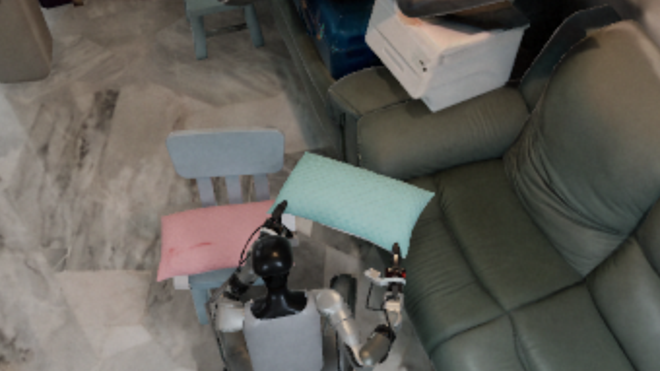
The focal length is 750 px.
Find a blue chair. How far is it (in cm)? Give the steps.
Location: (264, 144)
Edge pixels: (174, 169), (282, 162)
Apparent size = √((282 - 174)² + (169 - 162)²) = 108 px
Actual size ≈ 35.5 cm
Depth = focal length × actual size / apparent size = 750 × 35.5 / 108 = 246.5 cm
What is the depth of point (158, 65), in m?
3.47
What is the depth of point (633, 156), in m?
2.24
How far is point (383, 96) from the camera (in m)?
2.66
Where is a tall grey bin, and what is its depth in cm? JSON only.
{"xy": [8, 47], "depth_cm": 317.2}
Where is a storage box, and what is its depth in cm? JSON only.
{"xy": [468, 45], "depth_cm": 243.1}
